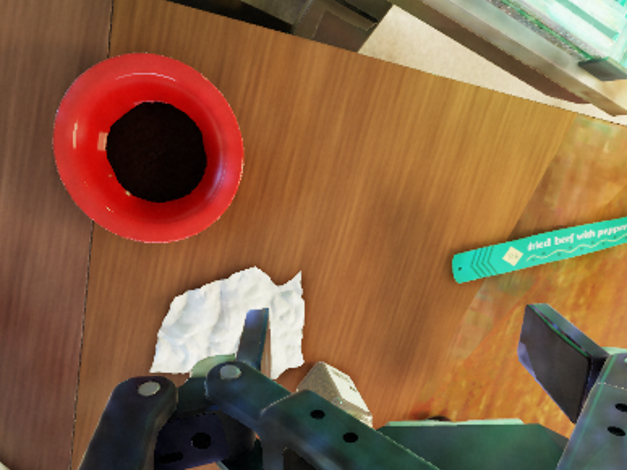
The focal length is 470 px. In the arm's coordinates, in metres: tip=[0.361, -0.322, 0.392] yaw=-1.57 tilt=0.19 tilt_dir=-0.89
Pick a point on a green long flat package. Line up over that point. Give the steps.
Green long flat package: at (462, 266)
Where the gripper would land: (286, 220)
Offset right in the picture ≈ 0.186 m
Offset up in the picture ≈ -0.053 m
Picture right, in the arm's axes = (cos(yaw), sin(yaw)) = (cos(-1.57), sin(-1.57)) = (0.001, -1.000)
Picture up, in the arm's axes = (-sin(yaw), cos(yaw)) = (1.000, 0.001)
Move = offset right × picture right + offset up × picture up = 0.186 × (0.001, -1.000) + (-0.053) × (1.000, 0.001) = (-0.053, -0.186) m
Target = tip + move = (0.361, -0.322) + (-0.053, -0.186) = (0.308, -0.508) m
Distance to move = √((-0.053)² + (-0.186)²) = 0.193 m
Lined up before the move (within 0.02 m)? 0.193 ≥ 0.02, so no
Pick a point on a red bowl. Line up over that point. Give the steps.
Red bowl: at (109, 130)
Where the gripper would land: (286, 220)
Offset right in the picture ≈ -0.152 m
Offset up in the picture ≈ 0.082 m
Picture right, in the arm's axes = (cos(yaw), sin(yaw)) = (cos(-1.57), sin(-1.57)) = (0.001, -1.000)
Picture up, in the arm's axes = (-sin(yaw), cos(yaw)) = (1.000, 0.001)
Move = offset right × picture right + offset up × picture up = -0.152 × (0.001, -1.000) + 0.082 × (1.000, 0.001) = (0.082, 0.152) m
Target = tip + move = (0.361, -0.322) + (0.082, 0.152) = (0.443, -0.170) m
Distance to move = √(0.082² + 0.152²) = 0.173 m
Lined up before the move (within 0.02 m)? 0.173 ≥ 0.02, so no
